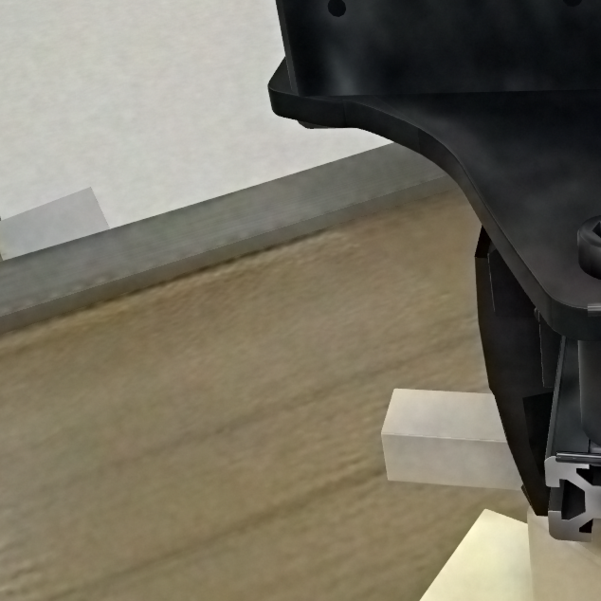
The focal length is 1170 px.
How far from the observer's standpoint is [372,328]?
31.1 cm

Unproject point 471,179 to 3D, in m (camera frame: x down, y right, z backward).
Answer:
(-0.011, 0.016, -0.106)

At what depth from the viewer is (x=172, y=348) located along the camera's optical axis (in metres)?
0.32

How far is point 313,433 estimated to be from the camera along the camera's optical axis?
0.28 meters

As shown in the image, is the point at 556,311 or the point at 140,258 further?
the point at 140,258

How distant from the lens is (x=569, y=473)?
10.1 centimetres

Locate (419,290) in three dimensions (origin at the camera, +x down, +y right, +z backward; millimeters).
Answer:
(-3, 33, -322)

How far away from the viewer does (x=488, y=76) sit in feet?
0.39

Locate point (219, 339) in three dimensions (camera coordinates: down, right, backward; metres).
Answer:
(0.011, -0.022, -0.318)

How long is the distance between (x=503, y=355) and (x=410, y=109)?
0.03m

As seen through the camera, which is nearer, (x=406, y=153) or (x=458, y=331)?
(x=458, y=331)

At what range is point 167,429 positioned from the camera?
0.954 ft

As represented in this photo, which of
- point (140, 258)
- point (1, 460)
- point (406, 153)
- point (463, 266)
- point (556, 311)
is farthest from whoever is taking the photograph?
point (406, 153)

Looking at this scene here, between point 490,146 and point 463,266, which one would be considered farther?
point 463,266

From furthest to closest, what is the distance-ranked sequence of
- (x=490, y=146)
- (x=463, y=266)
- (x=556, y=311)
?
(x=463, y=266)
(x=490, y=146)
(x=556, y=311)

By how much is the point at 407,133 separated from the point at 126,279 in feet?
0.80

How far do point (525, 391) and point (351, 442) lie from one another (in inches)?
5.68

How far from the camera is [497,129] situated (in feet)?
0.37

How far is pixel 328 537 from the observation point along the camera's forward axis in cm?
25.3

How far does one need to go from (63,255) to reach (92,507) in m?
0.12

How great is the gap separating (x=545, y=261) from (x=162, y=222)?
0.29 m

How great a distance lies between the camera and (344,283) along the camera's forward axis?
33.0 centimetres

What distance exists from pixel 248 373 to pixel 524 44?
0.20m
